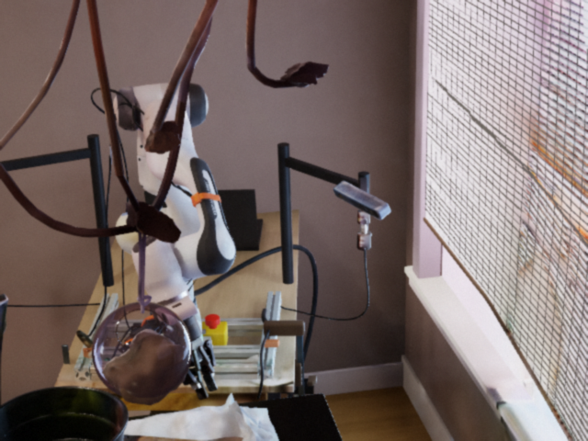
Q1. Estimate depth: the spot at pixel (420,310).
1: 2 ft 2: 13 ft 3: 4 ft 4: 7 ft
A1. 2: 13 ft

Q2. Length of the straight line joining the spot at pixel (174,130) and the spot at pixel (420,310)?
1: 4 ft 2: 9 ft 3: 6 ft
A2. 2: 9 ft

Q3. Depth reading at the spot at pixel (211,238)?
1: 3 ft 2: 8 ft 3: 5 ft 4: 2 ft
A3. 2: 8 ft

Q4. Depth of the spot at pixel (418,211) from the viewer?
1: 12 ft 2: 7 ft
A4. 1: 12 ft

